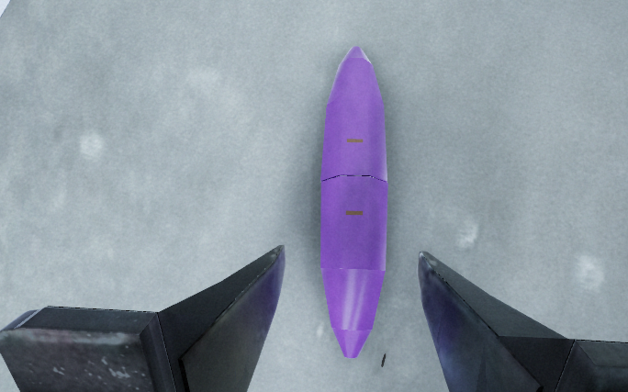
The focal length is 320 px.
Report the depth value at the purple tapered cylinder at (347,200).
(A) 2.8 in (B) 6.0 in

(B) 6.0 in

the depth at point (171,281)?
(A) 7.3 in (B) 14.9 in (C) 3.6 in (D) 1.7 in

(A) 7.3 in

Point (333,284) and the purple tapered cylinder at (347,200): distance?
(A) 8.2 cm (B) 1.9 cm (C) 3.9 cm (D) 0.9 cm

(C) 3.9 cm

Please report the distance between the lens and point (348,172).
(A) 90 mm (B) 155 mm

(B) 155 mm

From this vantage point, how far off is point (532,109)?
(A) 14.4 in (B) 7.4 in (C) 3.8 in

(B) 7.4 in

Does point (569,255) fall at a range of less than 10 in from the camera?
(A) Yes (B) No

(A) Yes

